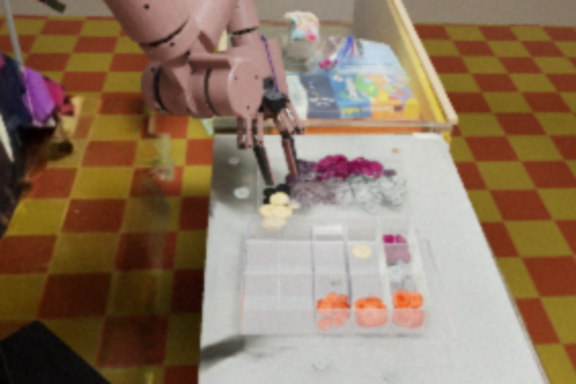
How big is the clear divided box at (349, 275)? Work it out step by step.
True size ≈ 23.3 cm
Opposite edges: (243, 275), (424, 275)
Apparent size = 424 − 243 = 181 px
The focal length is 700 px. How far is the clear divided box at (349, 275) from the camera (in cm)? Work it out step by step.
Distance = focal length × true size / apparent size = 700 × 23.3 / 181 = 90.1 cm
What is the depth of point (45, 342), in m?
1.707
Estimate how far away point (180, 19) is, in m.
0.720
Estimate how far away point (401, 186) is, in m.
1.134
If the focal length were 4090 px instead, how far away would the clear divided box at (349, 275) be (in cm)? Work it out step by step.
Distance = focal length × true size / apparent size = 4090 × 23.3 / 181 = 526.5 cm
